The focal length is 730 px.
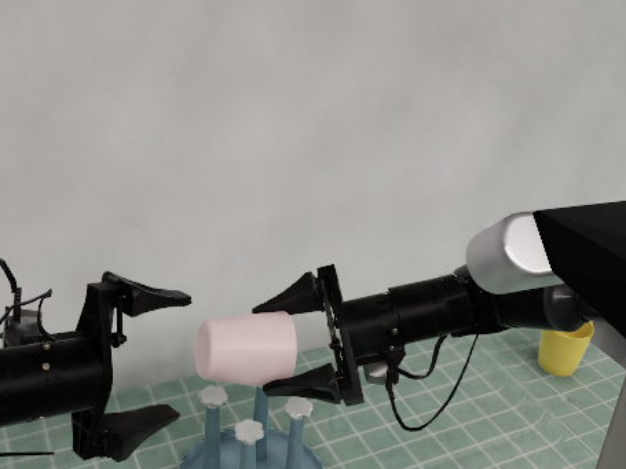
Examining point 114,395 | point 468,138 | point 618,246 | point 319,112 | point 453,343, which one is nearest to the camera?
point 618,246

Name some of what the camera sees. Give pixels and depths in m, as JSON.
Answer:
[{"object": "pink cup", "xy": [222, 355], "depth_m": 0.673}]

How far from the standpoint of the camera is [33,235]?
0.864 m

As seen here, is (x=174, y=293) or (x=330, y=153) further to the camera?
(x=330, y=153)

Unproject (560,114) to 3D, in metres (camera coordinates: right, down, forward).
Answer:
(0.389, -0.188, 1.132)

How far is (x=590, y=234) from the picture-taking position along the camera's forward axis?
25.1cm

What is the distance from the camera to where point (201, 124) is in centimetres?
88.6

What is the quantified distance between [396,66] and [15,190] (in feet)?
1.645

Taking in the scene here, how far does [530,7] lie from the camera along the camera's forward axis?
1.010 meters

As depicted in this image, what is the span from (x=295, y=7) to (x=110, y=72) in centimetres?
23.1

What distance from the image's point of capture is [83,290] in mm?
927

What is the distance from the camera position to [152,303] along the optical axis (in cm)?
59.6

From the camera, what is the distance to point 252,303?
41.38 inches

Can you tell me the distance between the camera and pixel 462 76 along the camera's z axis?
3.339ft

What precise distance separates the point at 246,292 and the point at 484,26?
49.8 cm

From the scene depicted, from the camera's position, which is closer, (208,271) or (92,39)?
(92,39)

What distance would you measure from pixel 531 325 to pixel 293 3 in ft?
1.540

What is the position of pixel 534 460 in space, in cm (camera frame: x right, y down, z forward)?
(29.4, 29.9, 97.2)
